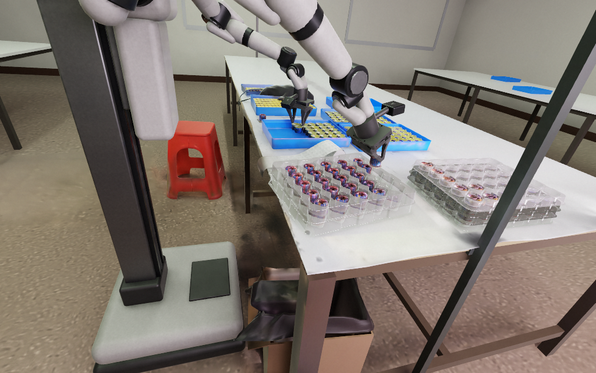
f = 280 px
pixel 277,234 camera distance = 1.7 m
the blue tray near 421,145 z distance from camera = 1.1 m
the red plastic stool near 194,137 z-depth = 1.8 m
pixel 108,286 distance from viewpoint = 1.3 m
